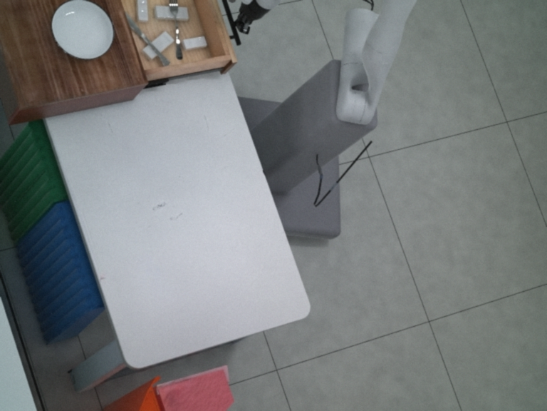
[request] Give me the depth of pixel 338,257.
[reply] 5.2 m
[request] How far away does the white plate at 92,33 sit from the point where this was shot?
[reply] 4.3 m
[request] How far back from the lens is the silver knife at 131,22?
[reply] 4.5 m
